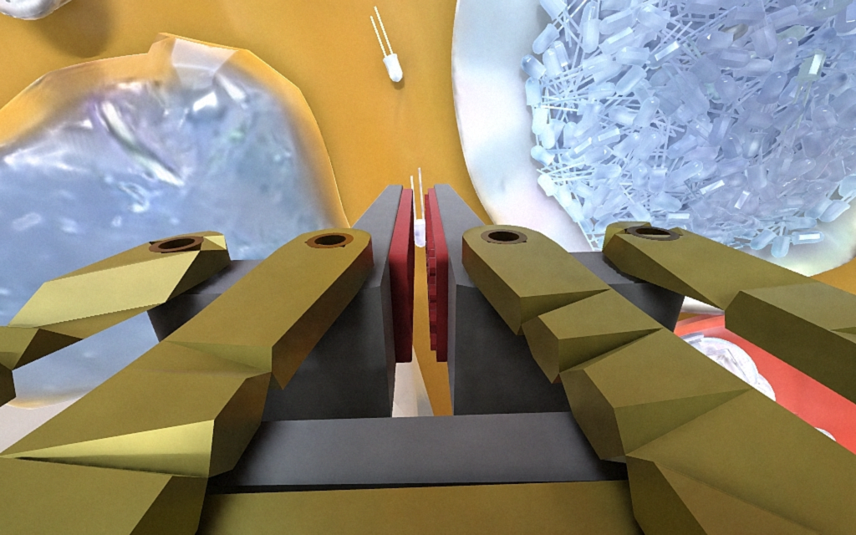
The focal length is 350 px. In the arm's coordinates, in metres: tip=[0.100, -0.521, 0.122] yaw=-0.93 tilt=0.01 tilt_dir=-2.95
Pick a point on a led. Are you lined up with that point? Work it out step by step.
Led: pixel (804, 73)
Going straight down, the gripper lands at: (419, 190)
Offset right in the image ≈ 0.122 m
Offset up in the image ≈ 0.042 m
Image right, in the arm's axes = (cos(yaw), sin(yaw)) = (cos(-0.93), sin(-0.93)) = (0.598, -0.802)
Image up, in the arm's axes = (-sin(yaw), cos(yaw)) = (0.802, 0.598)
Move = offset right · image right + offset up · image up = 0.122 · (0.598, -0.802) + 0.042 · (0.802, 0.598) = (0.107, -0.073) m
New position = tip + move = (0.100, -0.521) + (0.107, -0.073) = (0.207, -0.594) m
Distance to move = √(0.107² + (-0.073)²) = 0.130 m
Lined up (within 0.02 m)? 0.130 ≥ 0.02, so no
